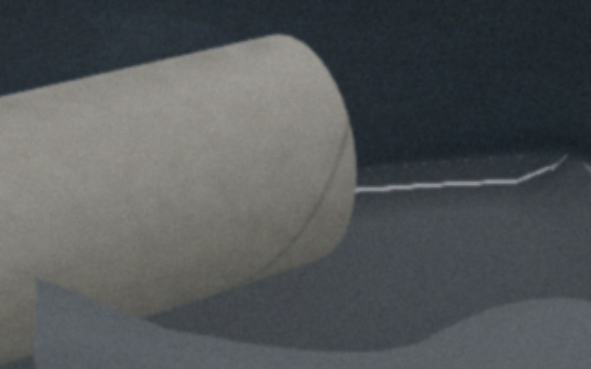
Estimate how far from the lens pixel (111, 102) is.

about 272 mm

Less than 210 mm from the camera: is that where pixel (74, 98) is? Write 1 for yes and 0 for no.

0

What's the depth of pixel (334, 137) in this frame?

about 292 mm

